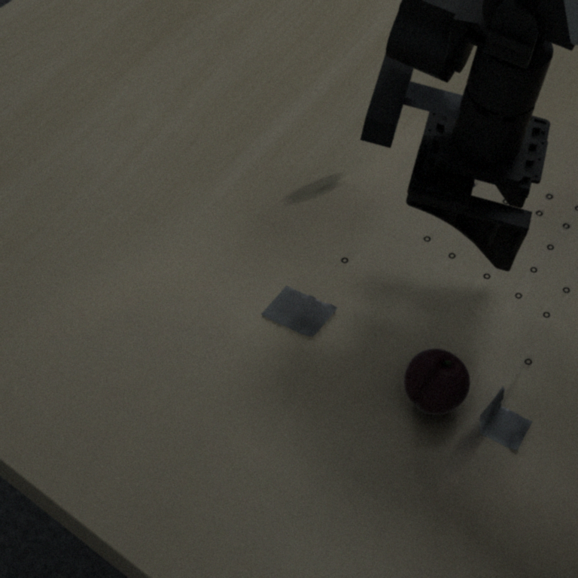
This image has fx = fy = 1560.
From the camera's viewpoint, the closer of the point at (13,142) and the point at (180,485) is the point at (180,485).
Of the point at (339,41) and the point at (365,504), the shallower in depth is the point at (365,504).
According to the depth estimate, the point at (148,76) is 5 ft from the camera.
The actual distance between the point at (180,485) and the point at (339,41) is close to 2 ft.
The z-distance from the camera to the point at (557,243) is 5 ft.
